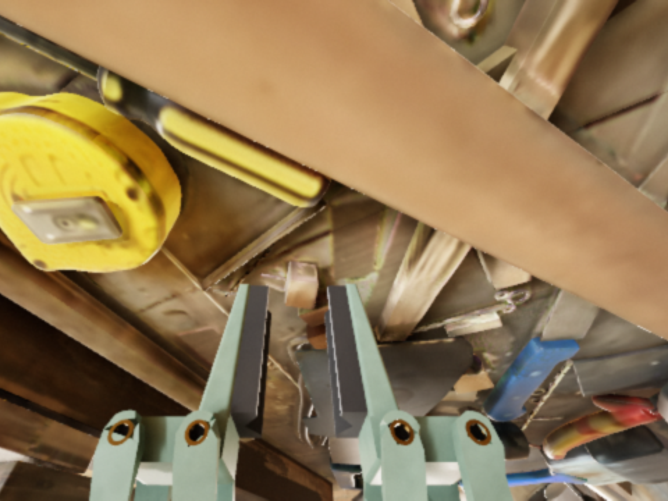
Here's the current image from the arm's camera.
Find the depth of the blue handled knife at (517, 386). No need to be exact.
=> 22 cm
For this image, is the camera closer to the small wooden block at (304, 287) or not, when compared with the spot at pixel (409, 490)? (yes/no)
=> no
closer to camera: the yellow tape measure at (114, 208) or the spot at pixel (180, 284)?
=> the yellow tape measure at (114, 208)
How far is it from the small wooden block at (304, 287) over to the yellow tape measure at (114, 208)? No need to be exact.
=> 8 cm
